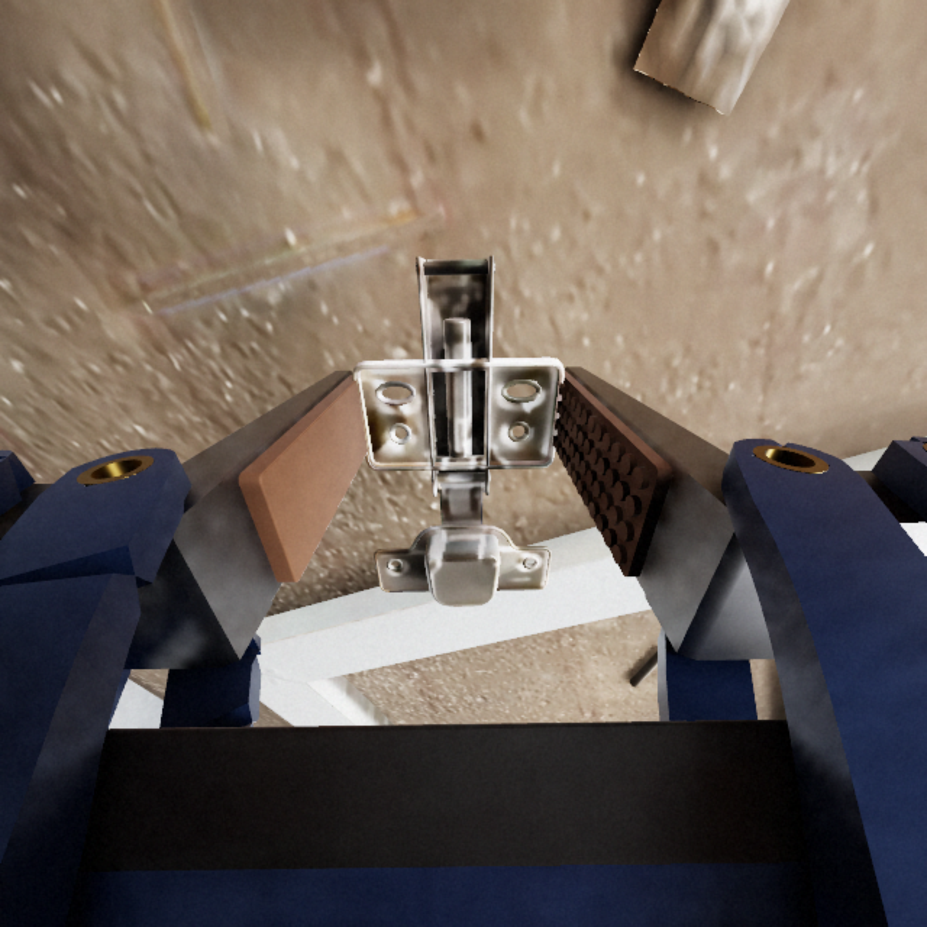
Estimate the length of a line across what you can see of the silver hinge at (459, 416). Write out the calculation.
Actual span ≈ 10.3 cm
Opposite edges: (456, 259), (463, 606)
Span in pixels = sqrt((463 - 456)^2 + (606 - 259)^2) = 347 px
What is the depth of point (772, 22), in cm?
8.5
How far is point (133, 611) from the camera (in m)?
0.02
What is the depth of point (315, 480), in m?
0.06
